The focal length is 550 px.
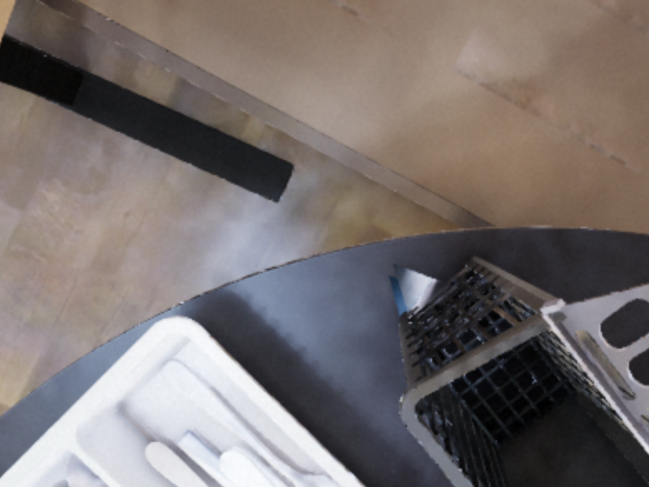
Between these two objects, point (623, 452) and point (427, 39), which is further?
point (427, 39)

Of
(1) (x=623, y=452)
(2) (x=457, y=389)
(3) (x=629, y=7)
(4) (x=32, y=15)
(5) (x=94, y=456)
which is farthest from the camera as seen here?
(4) (x=32, y=15)

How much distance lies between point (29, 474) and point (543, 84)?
1005 mm

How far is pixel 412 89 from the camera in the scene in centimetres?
103.5

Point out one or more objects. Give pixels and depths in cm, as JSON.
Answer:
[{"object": "grey basket", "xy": [603, 469], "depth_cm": 24.8}]

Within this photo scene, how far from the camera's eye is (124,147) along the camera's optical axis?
1082 millimetres

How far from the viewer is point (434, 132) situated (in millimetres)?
1038

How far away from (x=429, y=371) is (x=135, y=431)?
0.610ft

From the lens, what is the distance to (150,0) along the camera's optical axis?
3.459 feet

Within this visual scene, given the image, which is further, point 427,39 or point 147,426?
point 427,39

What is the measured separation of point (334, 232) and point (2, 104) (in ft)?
2.22

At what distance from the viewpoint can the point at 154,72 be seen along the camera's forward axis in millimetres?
1069

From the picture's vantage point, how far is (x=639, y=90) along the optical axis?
39.72 inches

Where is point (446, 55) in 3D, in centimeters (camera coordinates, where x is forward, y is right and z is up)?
(102.7, 22.9, 34.9)

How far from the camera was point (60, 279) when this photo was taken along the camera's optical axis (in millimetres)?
1108

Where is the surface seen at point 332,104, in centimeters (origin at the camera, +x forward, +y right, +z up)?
(104.6, 1.9, 26.1)

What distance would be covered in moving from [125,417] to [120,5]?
0.93 meters

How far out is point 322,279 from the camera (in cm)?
34.0
